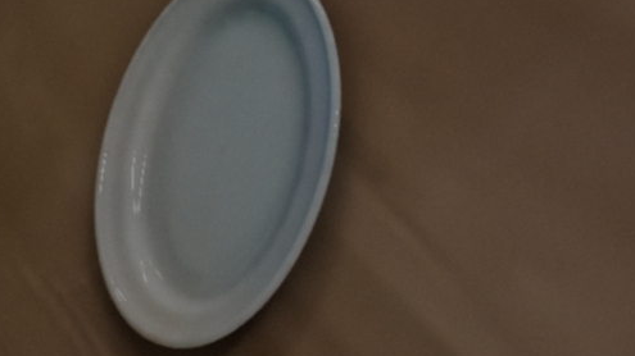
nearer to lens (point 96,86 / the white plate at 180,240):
white plate at 180,240
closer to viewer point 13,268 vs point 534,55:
point 534,55
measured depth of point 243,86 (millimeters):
359
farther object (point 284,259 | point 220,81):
point 220,81
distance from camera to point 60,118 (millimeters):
422
